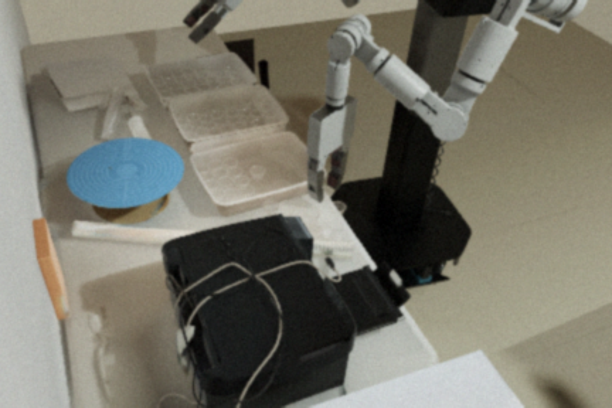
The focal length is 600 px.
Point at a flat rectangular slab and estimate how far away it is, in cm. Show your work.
Position in the image: (78, 82)
Edge pixels: (54, 83), (124, 73)
Size in pixels = √((124 - 54)² + (83 - 73)²) = 71 px
True size ≈ 23.9 cm
Depth = focal length · true size / size in pixels = 600 · 23.9 / 71 = 202.0 cm
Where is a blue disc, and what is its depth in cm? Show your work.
Position in the image: (139, 166)
Edge pixels: (66, 172), (182, 172)
Size in pixels = 182 - 66 = 116 px
True size ≈ 30.2 cm
Depth = focal length · true size / size in pixels = 600 · 30.2 / 116 = 156.2 cm
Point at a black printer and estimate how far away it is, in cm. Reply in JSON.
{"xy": [323, 352], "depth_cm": 109.9}
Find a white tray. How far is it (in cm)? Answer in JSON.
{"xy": [217, 61], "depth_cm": 220.5}
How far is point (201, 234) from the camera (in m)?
1.322
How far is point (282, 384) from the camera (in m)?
1.152
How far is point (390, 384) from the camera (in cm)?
107.6
